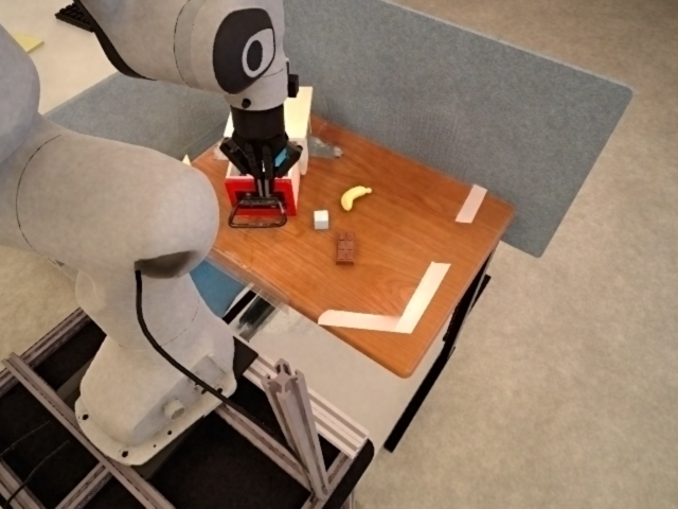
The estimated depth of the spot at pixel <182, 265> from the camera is 37.5 centimetres.
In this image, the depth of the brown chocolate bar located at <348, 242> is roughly 79.8 centimetres.
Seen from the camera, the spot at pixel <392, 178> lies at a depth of 90.3 centimetres.
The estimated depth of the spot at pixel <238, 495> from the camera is 61.1 centimetres.
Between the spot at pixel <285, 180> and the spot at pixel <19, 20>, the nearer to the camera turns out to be the spot at pixel <285, 180>.
